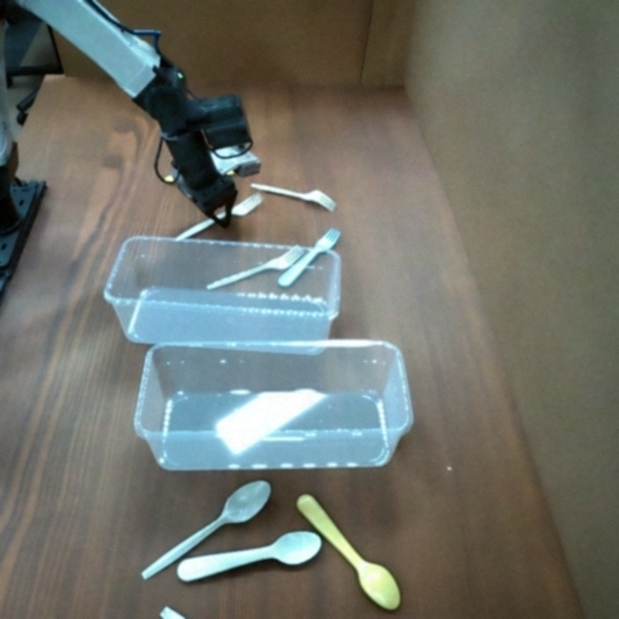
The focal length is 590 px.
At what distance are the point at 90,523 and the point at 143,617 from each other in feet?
0.413

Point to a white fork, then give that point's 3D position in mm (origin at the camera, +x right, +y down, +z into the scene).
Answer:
[317, 193], at (14, -212, 1080)

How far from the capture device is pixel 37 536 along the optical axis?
668 mm

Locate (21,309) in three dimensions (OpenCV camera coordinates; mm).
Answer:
(-435, 1, 891)

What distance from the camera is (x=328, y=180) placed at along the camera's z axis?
1140 mm

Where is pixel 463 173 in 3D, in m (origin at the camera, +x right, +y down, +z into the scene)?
(0.267, -0.235, 1.019)

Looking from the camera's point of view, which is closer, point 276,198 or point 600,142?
point 600,142

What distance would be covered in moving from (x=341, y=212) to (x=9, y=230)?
0.556 metres

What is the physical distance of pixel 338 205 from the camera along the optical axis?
108.8 cm

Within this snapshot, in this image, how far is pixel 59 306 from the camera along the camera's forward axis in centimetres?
89.8

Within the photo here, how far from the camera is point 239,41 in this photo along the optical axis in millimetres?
1318

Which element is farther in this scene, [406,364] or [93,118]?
[93,118]

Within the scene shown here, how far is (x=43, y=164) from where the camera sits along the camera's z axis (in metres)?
1.137

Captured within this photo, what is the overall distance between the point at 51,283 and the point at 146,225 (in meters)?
0.190

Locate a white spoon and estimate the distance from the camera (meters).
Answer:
(243, 500), 0.702 meters

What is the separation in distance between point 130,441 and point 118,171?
1.946 feet

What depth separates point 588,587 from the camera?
626 millimetres

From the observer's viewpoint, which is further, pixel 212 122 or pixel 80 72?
pixel 80 72

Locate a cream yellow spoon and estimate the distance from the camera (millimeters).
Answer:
(380, 578), 638 millimeters

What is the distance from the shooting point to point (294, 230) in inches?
40.79
